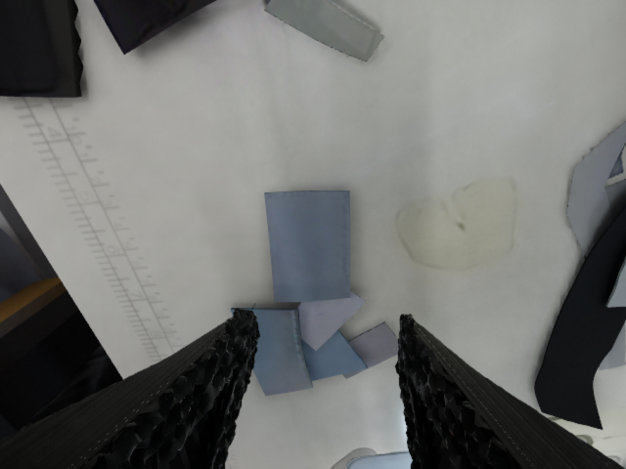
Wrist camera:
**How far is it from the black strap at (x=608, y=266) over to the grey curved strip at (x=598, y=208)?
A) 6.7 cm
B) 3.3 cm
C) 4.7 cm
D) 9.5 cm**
B) 3.3 cm

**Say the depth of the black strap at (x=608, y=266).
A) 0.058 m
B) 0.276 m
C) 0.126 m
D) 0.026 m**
C) 0.126 m

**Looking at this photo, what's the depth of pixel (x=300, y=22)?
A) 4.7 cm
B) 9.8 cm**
B) 9.8 cm

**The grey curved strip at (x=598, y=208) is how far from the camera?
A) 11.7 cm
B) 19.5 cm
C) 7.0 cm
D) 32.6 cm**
A) 11.7 cm

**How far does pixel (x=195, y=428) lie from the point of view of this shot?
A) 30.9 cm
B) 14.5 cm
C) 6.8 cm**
C) 6.8 cm

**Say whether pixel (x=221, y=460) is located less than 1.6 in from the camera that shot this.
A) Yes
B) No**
B) No

